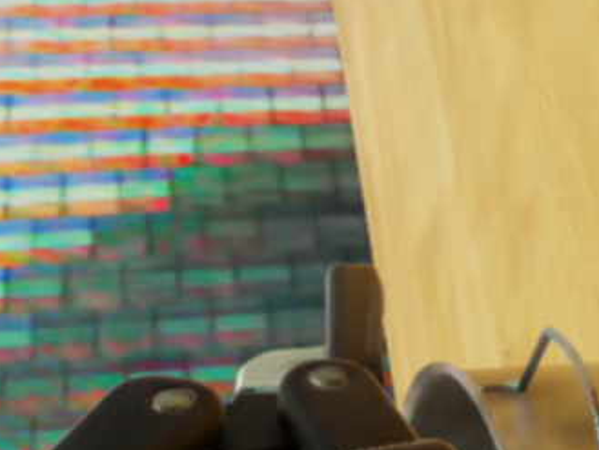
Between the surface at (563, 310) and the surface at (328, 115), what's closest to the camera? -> the surface at (563, 310)
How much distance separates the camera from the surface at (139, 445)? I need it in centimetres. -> ~10.6 cm
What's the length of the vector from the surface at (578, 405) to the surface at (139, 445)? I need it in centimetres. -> ~11.6 cm
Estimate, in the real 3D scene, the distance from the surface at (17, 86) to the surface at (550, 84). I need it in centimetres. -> ~62.6 cm
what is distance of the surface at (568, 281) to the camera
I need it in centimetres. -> ~31.1 cm
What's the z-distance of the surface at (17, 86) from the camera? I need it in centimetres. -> ~85.5 cm
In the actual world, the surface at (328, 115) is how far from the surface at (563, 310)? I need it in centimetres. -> ~57.5 cm
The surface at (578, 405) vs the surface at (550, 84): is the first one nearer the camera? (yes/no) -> yes
